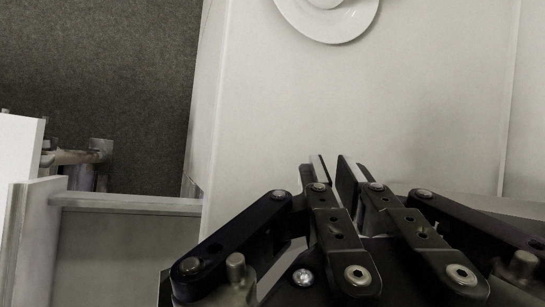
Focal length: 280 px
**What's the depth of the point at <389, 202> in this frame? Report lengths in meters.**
That's 0.112 meters.

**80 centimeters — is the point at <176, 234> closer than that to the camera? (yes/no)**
Yes

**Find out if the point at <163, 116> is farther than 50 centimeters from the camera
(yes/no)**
Yes

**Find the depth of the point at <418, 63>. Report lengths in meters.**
About 0.494 meters from the camera.

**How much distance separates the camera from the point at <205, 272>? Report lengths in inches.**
Roughly 3.1 inches.

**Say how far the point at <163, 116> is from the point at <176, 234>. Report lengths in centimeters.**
It comes to 77.0 centimeters.

